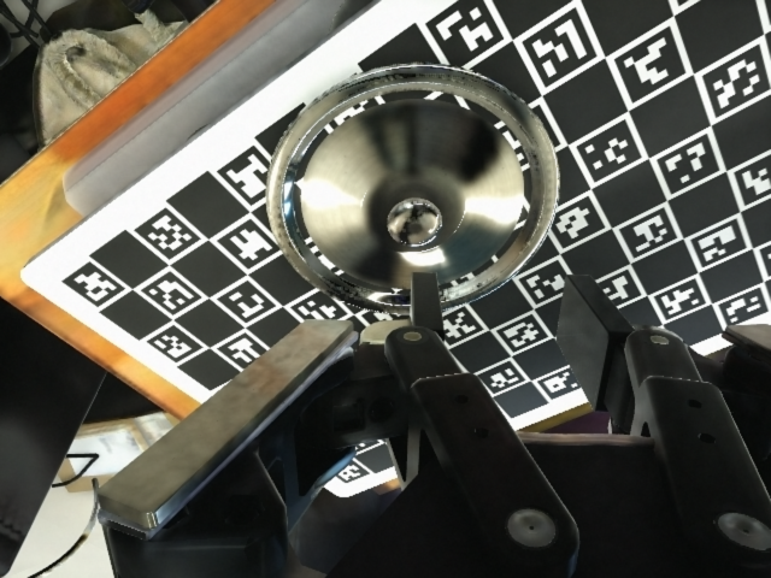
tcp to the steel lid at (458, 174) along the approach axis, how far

0.036 meters

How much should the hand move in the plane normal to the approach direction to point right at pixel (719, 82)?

0.068 meters to the right, 0.057 meters up

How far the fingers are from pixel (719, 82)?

0.095 meters

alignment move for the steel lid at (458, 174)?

0.009 meters to the left, 0.028 meters up

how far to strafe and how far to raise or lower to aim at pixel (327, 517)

0.067 meters to the left, 0.183 meters down

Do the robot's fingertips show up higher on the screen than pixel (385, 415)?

yes

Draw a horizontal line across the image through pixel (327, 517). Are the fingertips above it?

yes

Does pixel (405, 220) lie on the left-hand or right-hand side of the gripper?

left

